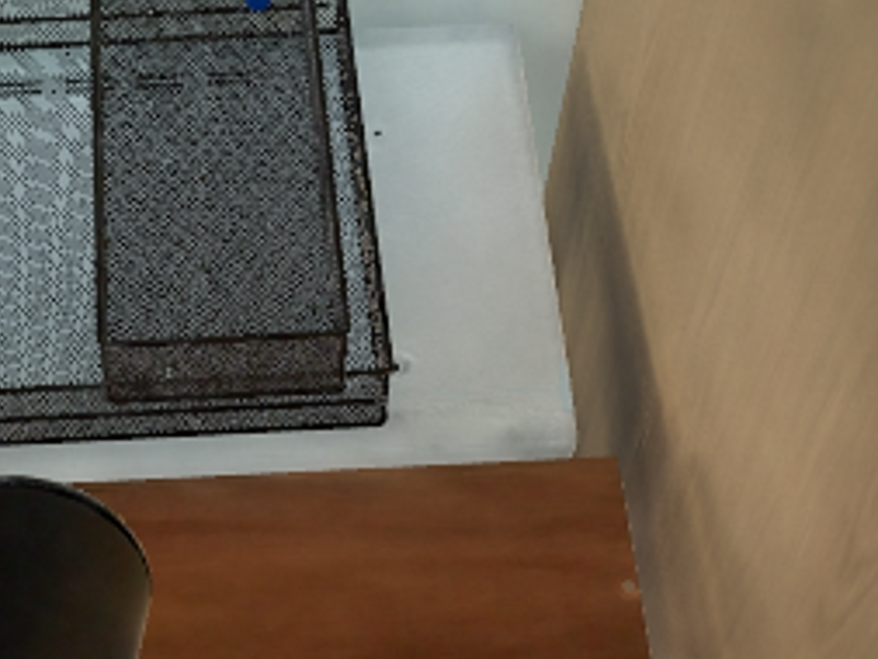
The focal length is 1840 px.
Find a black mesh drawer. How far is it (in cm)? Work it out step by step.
Position in the image: (265, 310)
Opposite edges: (94, 154), (332, 150)
Size in pixels = √((332 - 94)² + (154 - 150)²) = 238 px
Real size ≈ 12.5 cm
Distance = focal length × real size / size in pixels = 1840 × 12.5 / 238 = 96.6 cm
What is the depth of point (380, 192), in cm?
99.9
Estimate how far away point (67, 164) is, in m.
1.01
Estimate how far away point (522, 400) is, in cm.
92.6
